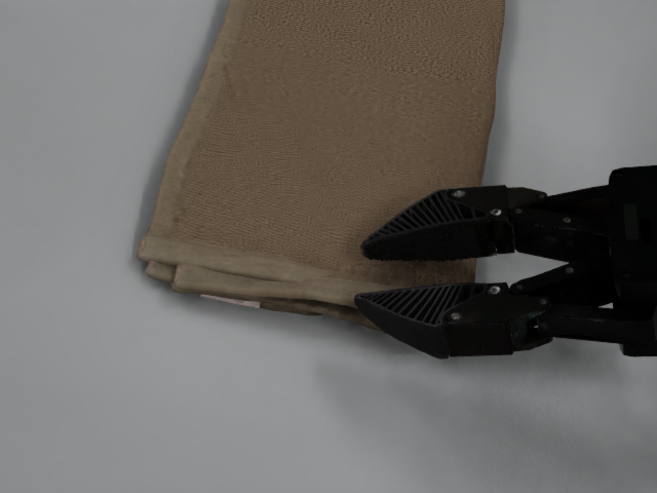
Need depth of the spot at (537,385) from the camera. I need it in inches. 29.5 in
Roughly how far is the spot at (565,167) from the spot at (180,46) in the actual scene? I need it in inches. 9.6 in
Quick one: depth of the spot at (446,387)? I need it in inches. 29.1 in
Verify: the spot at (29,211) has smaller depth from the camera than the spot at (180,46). yes
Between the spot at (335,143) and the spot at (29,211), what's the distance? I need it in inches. 6.8 in
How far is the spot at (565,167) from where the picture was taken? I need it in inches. 34.4 in
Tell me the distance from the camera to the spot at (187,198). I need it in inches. 30.7 in
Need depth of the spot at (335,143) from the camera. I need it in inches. 32.5 in
